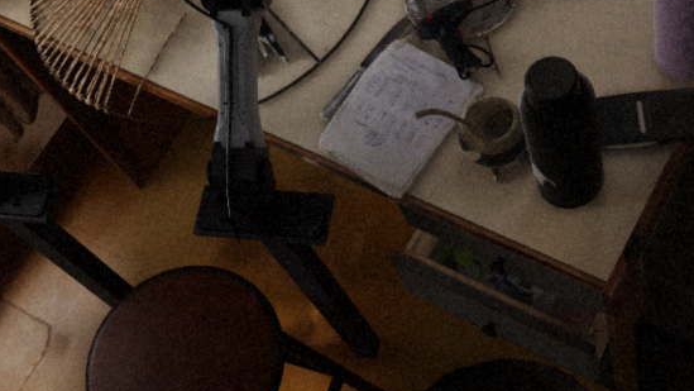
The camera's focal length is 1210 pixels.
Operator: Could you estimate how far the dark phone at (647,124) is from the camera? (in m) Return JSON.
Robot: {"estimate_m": 1.76}
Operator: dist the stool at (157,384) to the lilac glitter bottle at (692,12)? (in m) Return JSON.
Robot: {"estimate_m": 1.09}
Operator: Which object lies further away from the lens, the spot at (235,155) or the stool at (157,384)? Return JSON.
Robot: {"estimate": "stool at (157,384)"}
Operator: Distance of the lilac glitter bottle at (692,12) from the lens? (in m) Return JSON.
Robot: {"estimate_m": 1.61}
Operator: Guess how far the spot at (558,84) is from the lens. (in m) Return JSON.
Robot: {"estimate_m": 1.50}
